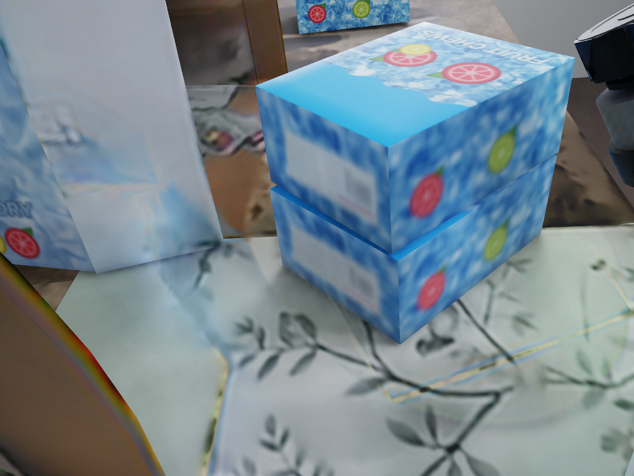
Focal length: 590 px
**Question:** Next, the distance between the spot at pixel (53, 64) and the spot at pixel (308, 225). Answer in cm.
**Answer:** About 24.1 cm.

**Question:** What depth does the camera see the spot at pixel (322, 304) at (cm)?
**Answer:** About 52.1 cm.

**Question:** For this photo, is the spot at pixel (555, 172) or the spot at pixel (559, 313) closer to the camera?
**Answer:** The spot at pixel (559, 313).

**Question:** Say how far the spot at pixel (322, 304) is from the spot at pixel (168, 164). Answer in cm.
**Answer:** About 18.9 cm.

